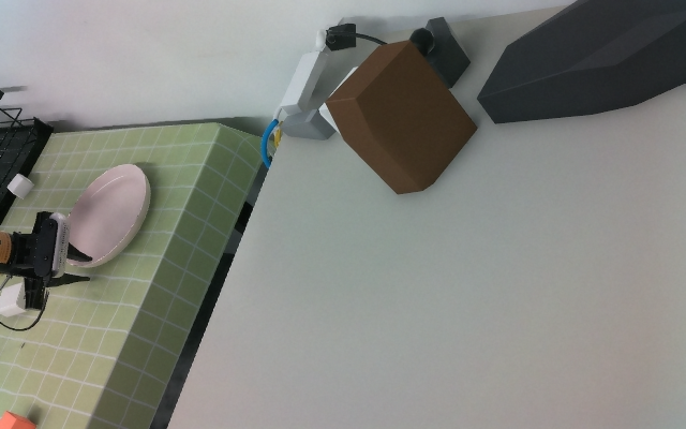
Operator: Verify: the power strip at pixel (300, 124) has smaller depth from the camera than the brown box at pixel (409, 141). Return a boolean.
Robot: false
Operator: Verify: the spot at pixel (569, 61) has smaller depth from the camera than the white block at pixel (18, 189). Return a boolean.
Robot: true
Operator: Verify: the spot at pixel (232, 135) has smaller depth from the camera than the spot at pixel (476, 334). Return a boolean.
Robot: false
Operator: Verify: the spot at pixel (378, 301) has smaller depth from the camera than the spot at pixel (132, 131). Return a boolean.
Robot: true
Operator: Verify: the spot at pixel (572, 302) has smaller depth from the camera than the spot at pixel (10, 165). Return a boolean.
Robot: true
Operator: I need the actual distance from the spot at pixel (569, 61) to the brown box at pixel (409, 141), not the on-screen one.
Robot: around 16.4 cm
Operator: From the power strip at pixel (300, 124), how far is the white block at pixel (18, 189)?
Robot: around 76.1 cm
